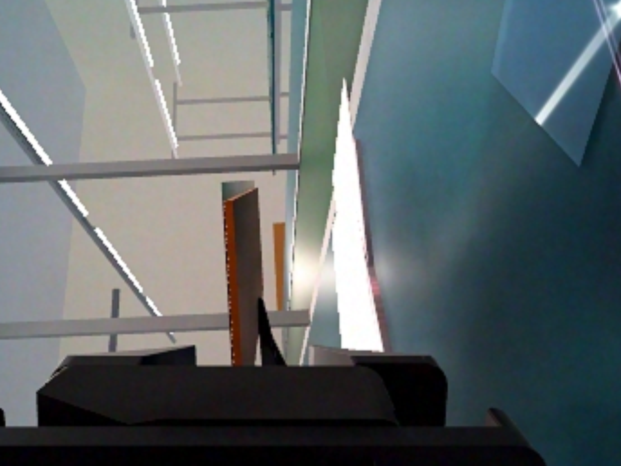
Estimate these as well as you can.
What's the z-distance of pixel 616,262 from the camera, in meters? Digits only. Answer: 0.203
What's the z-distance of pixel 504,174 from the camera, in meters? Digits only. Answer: 0.290
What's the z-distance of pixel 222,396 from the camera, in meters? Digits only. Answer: 0.118
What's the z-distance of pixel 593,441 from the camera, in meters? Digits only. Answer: 0.224
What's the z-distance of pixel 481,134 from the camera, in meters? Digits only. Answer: 0.317
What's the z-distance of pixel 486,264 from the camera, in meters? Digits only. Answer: 0.319
